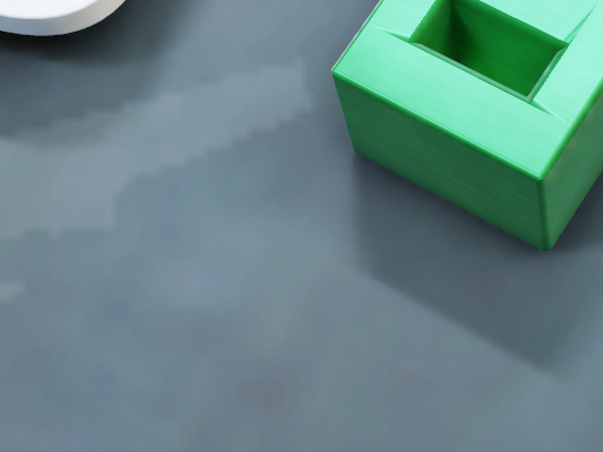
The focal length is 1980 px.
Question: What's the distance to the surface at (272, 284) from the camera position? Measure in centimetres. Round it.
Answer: 44 cm.

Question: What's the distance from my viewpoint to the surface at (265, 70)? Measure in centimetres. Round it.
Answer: 46 cm.

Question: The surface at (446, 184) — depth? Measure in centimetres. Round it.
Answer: 43 cm.

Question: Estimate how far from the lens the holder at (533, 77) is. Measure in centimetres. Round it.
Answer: 43 cm.

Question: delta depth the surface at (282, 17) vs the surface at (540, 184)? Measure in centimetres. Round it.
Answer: 7 cm.

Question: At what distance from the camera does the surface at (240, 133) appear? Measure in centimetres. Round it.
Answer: 46 cm.

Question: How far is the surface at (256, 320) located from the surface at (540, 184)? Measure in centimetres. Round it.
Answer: 7 cm.

